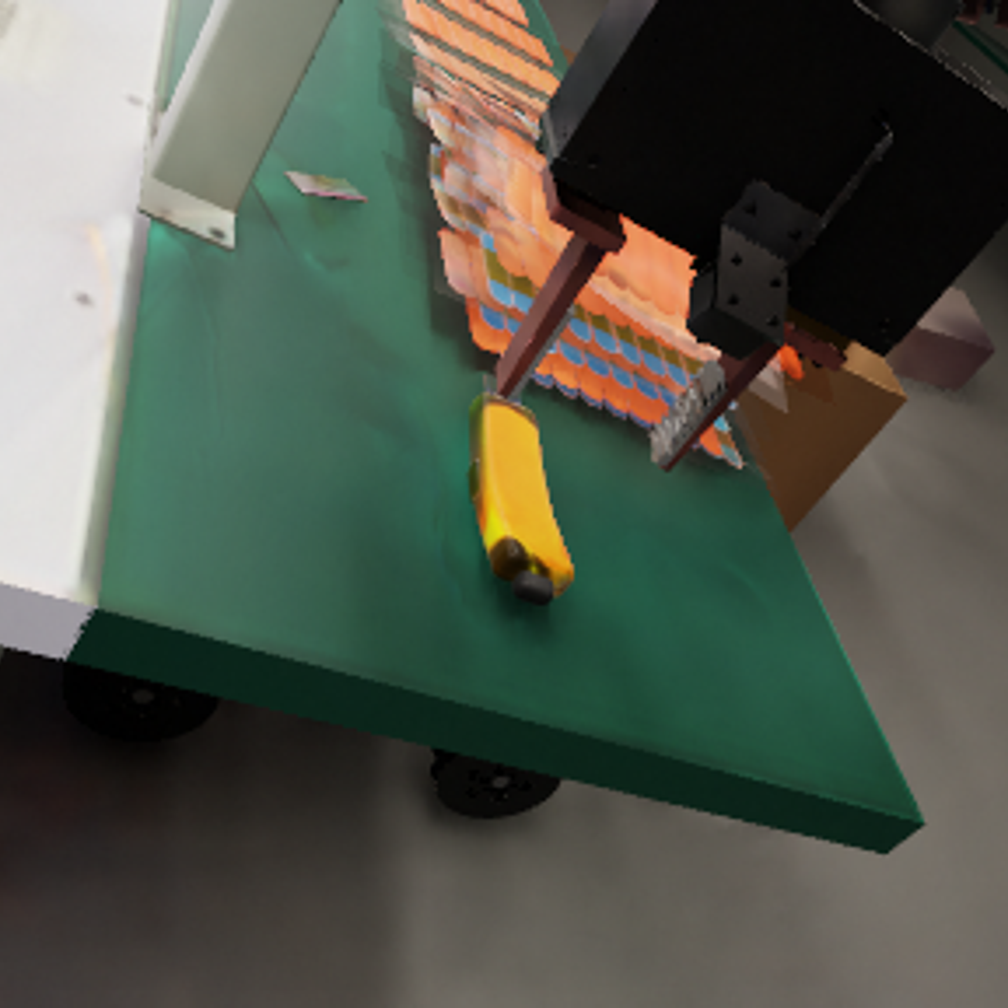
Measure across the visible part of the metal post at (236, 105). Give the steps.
Physical size ~ 5.1 cm
Edges: (178, 80), (279, 124)
Size in the image = sqrt((279 - 178)**2 + (124 - 80)**2) = 110 px
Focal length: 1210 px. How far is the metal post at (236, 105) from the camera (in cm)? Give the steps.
Depth = focal length * physical size / size in the image = 1210 * 5.1 / 110 = 56.1 cm
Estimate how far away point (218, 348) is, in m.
0.471
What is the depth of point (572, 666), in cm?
44.8
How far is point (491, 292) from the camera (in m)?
0.574
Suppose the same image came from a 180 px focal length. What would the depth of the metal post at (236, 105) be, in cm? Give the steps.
Depth = focal length * physical size / size in the image = 180 * 5.1 / 110 = 8.3 cm
